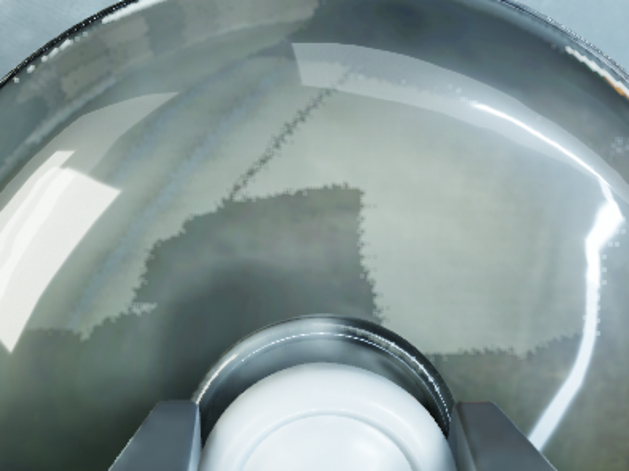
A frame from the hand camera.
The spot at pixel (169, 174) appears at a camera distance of 10.4 cm.
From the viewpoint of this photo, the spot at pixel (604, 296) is 10.8 cm away.
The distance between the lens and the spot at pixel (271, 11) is 10.6 cm.
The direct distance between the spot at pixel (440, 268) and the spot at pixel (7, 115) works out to 5.3 cm.
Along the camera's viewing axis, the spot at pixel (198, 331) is 10.5 cm out.
